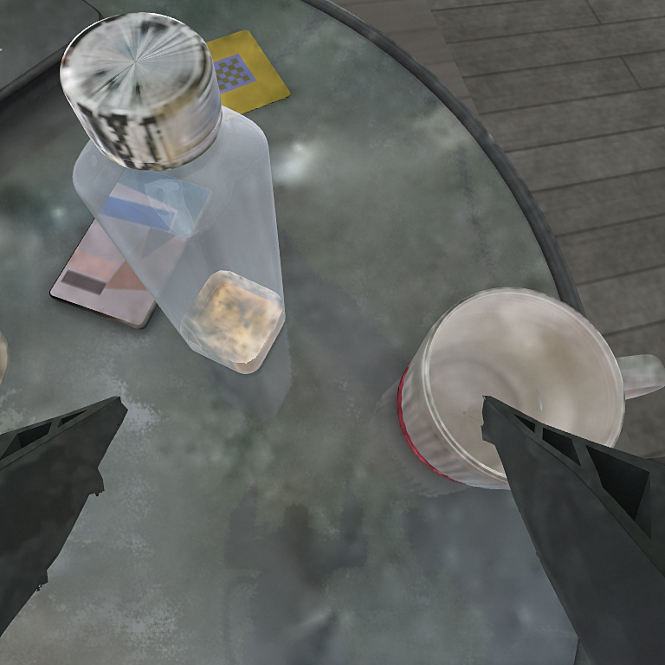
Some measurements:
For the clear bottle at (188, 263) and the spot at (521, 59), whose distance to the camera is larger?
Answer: spot at (521, 59)
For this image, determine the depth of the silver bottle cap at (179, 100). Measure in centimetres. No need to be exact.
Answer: 11
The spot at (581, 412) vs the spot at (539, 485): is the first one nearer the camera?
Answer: No.
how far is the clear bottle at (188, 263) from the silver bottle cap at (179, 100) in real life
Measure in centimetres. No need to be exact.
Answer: 5
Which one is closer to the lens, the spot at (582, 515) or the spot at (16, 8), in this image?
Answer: spot at (582, 515)
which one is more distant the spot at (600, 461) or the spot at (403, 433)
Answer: spot at (403, 433)
